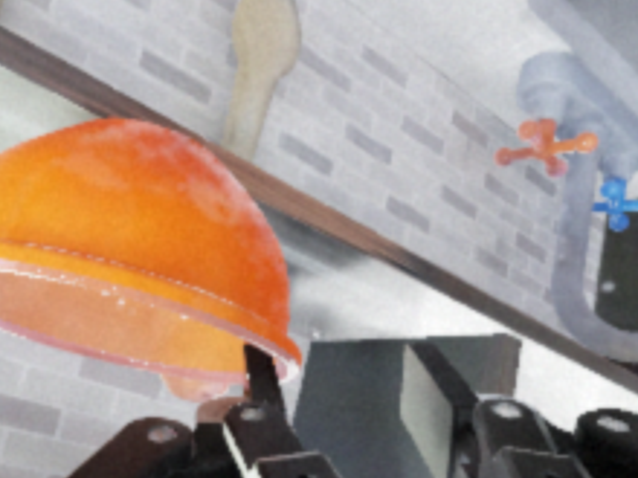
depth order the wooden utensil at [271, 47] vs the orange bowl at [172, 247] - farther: the wooden utensil
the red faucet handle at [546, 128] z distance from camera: 44.1 cm
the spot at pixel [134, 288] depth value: 12.3 cm
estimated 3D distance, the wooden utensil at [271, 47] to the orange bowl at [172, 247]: 25.3 cm
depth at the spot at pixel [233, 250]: 14.6 cm
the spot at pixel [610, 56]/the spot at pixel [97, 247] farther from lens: the spot at pixel [610, 56]
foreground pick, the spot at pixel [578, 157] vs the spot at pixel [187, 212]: the spot at pixel [187, 212]
